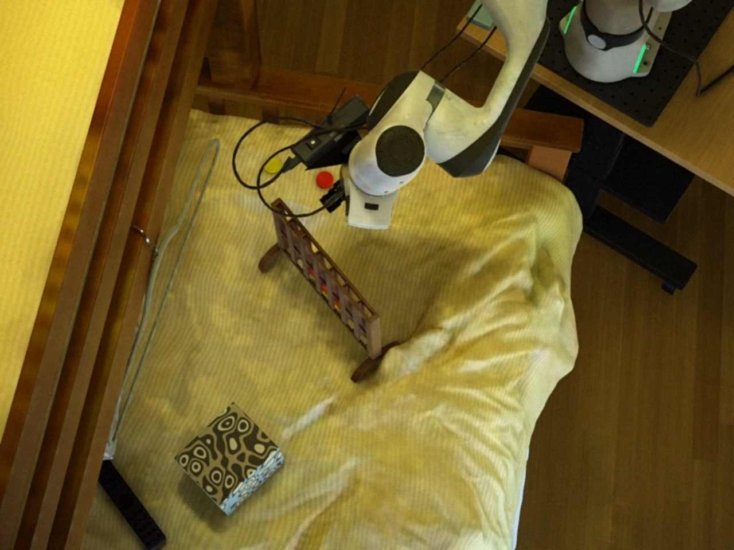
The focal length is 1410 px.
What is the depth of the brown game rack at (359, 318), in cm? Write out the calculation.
Physical size ≈ 27.3 cm
Edge pixels: (277, 242), (378, 363)
Size in the image = sqrt((378 - 277)^2 + (363 - 242)^2) = 158 px
Distance from the camera = focal length * physical size / size in the image = 1410 * 27.3 / 158 = 243.6 cm
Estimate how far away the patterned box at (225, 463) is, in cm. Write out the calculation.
Physical size ≈ 13.2 cm
Edge pixels: (200, 487), (261, 429)
Size in the image = sqrt((261 - 200)^2 + (487 - 429)^2) = 84 px
Distance from the camera = focal length * physical size / size in the image = 1410 * 13.2 / 84 = 221.6 cm
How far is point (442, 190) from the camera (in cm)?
251.9
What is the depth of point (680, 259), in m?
3.269
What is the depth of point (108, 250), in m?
1.565
